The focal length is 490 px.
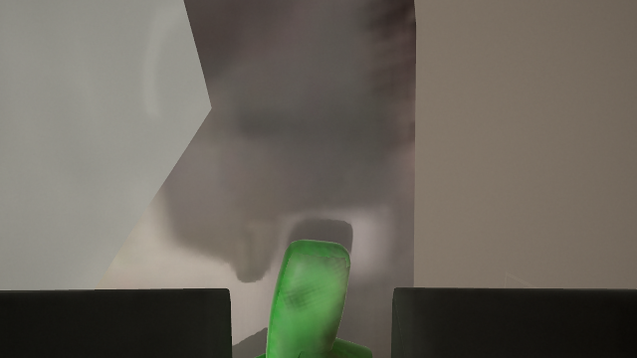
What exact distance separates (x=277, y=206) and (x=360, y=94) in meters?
0.024

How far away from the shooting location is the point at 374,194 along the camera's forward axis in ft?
0.288

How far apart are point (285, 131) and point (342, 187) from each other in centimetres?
1.5

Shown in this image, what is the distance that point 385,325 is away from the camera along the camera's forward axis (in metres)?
0.102

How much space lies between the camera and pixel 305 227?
0.088 m

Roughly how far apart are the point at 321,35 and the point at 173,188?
0.113 feet

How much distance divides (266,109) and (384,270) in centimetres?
4.0

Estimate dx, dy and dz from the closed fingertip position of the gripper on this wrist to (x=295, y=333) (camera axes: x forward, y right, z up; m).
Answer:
(0.009, -0.003, -0.004)

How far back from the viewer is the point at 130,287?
8.8cm

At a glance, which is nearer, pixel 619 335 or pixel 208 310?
pixel 619 335

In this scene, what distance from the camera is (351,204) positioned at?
0.088 meters

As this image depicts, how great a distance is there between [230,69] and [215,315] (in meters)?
0.036

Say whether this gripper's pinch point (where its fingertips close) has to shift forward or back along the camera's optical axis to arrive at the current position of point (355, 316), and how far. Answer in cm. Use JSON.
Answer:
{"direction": "forward", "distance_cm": 2.3}

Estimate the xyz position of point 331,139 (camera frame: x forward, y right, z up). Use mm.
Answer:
(82, 2, 7)

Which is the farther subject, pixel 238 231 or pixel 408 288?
pixel 238 231

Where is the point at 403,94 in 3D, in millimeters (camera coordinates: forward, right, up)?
(80, 14, 14)

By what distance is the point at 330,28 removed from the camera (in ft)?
0.241

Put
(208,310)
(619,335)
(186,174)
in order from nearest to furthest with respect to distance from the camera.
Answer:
(619,335), (208,310), (186,174)

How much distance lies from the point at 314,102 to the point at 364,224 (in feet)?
0.084

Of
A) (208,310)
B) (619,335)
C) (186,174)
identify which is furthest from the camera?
(186,174)

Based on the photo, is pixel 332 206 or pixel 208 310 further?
pixel 332 206

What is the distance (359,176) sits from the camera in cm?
8.6

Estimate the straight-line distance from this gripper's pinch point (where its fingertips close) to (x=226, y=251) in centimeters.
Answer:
2.2

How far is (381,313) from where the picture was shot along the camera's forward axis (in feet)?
0.330

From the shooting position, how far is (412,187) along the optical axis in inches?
3.48

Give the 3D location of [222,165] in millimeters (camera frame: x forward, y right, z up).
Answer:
(80, -16, 2)
